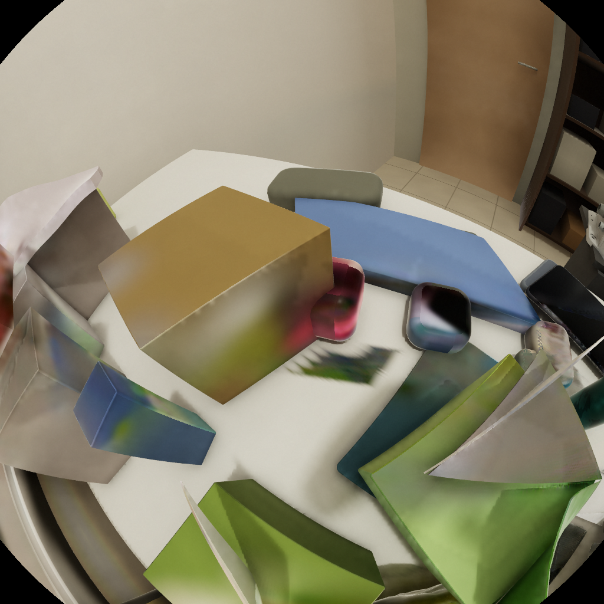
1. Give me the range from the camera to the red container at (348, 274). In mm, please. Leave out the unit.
207
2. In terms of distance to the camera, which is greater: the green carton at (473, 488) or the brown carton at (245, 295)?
brown carton
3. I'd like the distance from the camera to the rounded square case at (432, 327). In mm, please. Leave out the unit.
204
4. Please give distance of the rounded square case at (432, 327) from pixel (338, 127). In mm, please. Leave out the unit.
1379
